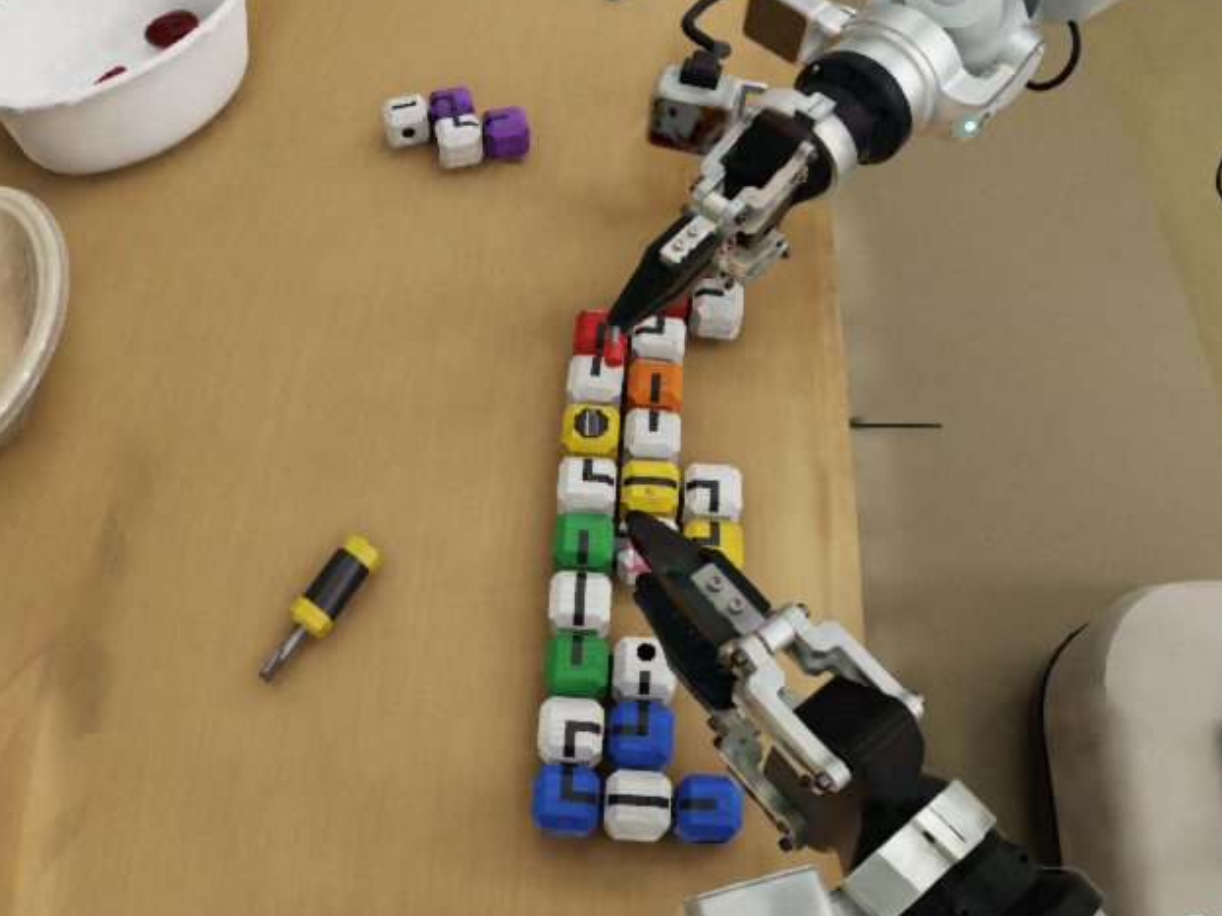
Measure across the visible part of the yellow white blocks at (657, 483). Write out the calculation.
True size: about 9.3 cm
Endpoints: (563, 457), (741, 506)
Size in the image = sqrt((741 - 563)^2 + (506 - 457)^2) = 185 px
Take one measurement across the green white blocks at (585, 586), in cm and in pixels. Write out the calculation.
True size: about 9.1 cm
Endpoints: (576, 698), (592, 514)
Size in the image = sqrt((592 - 576)^2 + (698 - 514)^2) = 185 px
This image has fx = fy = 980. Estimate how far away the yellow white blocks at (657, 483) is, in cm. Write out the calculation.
Distance from the camera = focal length * true size / size in the image = 980 * 9.3 / 185 = 49.3 cm
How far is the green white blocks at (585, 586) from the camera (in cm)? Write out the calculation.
Distance from the camera = focal length * true size / size in the image = 980 * 9.1 / 185 = 48.2 cm
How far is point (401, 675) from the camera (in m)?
0.457
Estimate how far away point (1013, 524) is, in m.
1.407
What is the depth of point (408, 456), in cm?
51.2
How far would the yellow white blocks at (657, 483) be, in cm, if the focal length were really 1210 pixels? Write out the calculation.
Distance from the camera = focal length * true size / size in the image = 1210 * 9.3 / 185 = 60.8 cm
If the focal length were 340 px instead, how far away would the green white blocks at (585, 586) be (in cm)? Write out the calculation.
Distance from the camera = focal length * true size / size in the image = 340 * 9.1 / 185 = 16.7 cm
